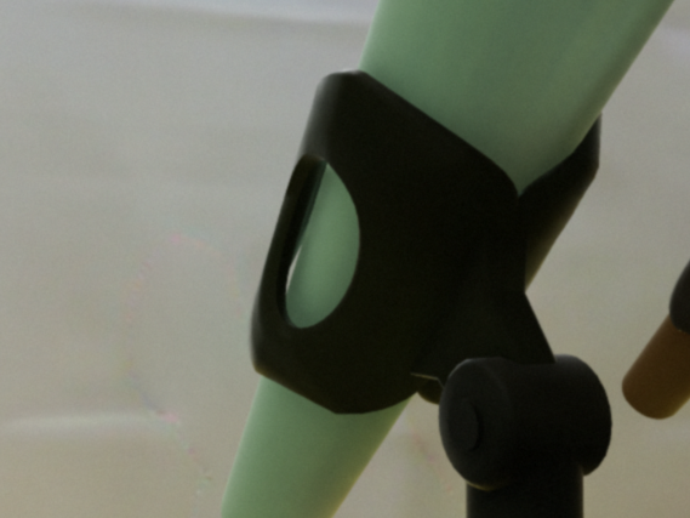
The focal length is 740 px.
Operator: What depth does the camera see pixel column 549, row 101 at? Roughly is fine.
Robot: It's about 8 cm away.
Operator: I want to know how far pixel column 323, row 499 is from the camera. Roughly is fine.
Robot: 14 cm, roughly.
Operator: Where along the depth axis is pixel column 427, row 147, counting from the camera? Roughly is fine.
Robot: Looks like 8 cm.
Operator: distance camera pixel column 568, row 504
Roughly is fine.
Robot: Pixel column 568, row 504 sits about 8 cm away.
Operator: Quick one: depth of pixel column 606, row 428? Roughly is fine.
Robot: About 8 cm.
